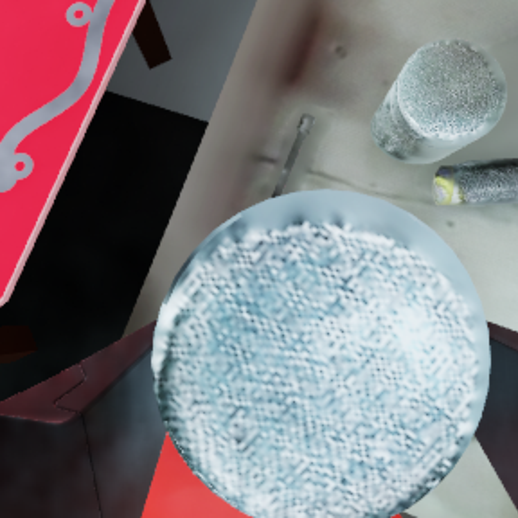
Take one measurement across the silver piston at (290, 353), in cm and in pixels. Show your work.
True size ≈ 6.1 cm
Endpoints: (153, 353), (488, 353)
Apparent size = 488 - 153 = 335 px
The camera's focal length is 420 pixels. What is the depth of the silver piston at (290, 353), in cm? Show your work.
Distance = focal length * true size / apparent size = 420 * 6.1 / 335 = 7.6 cm
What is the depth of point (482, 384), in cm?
7.7
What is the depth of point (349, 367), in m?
0.074
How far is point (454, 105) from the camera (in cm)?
21.6
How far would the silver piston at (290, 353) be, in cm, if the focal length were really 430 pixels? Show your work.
Distance = focal length * true size / apparent size = 430 * 6.1 / 335 = 7.8 cm
